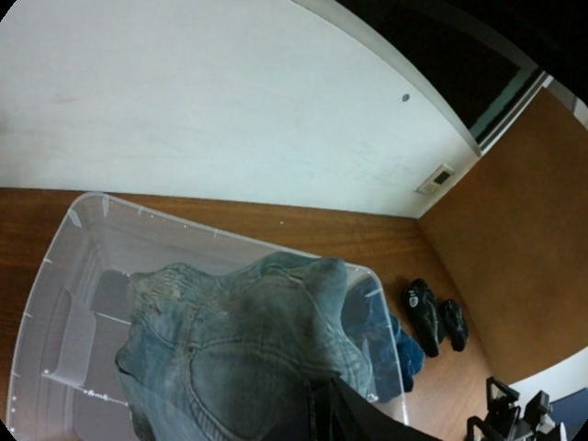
Query: Determine the distance from the small black folded garment at <453, 315> to the spot at pixel <268, 299>.
Result: It's about 0.678m.
Query: Distance of the small black folded garment at <453, 315> from the lens?
Result: The small black folded garment at <453, 315> sits about 0.554m away.
Query: Next, the distance between the spot at pixel <452, 52> and the spot at pixel <167, 80>.
Result: My estimate is 0.549m.
